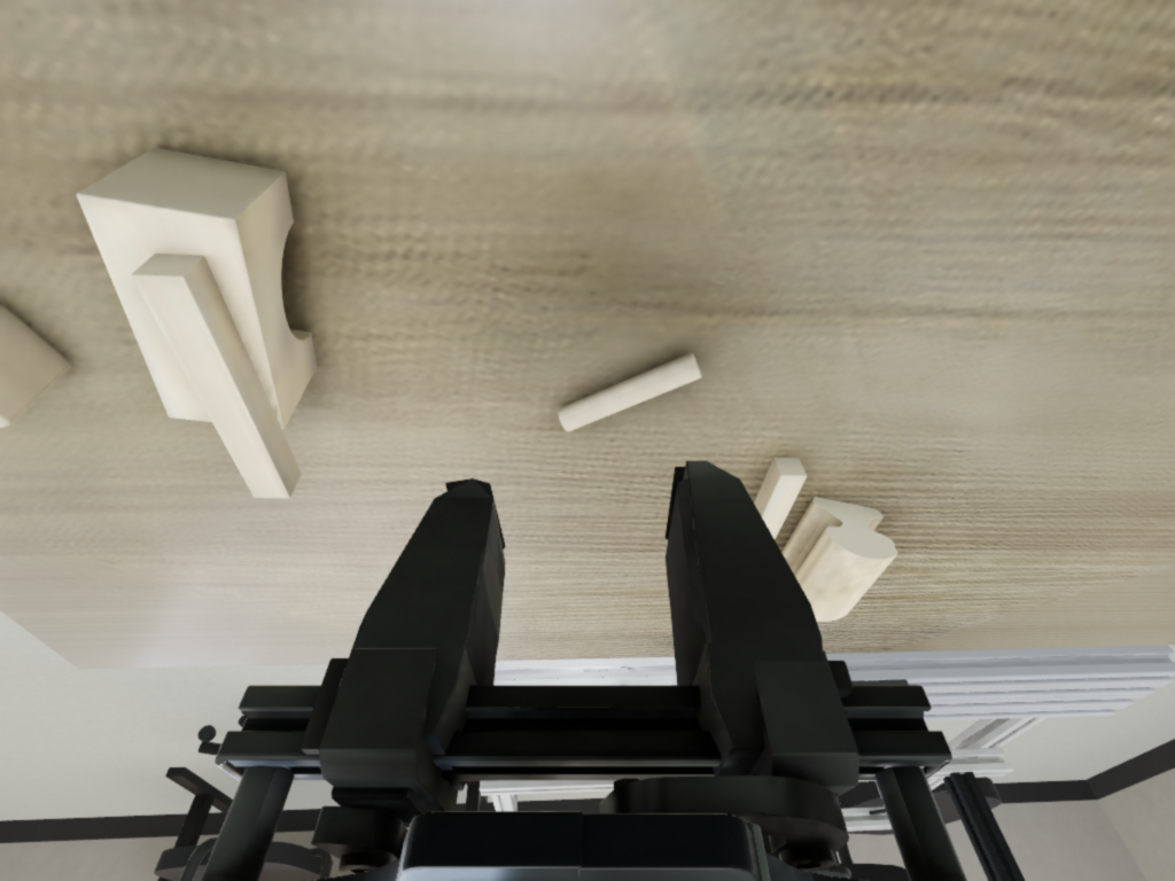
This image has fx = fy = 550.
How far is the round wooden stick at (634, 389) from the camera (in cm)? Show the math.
True size ≈ 4.9 cm
Edge pixels: (560, 421), (697, 364)
Size in the image = √((697 − 560)² + (421 − 364)²) = 148 px
Depth = focal length × true size / size in the image = 550 × 4.9 / 148 = 18.2 cm
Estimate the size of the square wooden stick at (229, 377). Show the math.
True size ≈ 6.9 cm
Edge pixels: (161, 253), (292, 492)
Size in the image = √((292 − 161)² + (492 − 253)²) = 273 px
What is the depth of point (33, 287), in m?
0.155
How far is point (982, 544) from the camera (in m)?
0.261
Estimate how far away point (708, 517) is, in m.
0.093
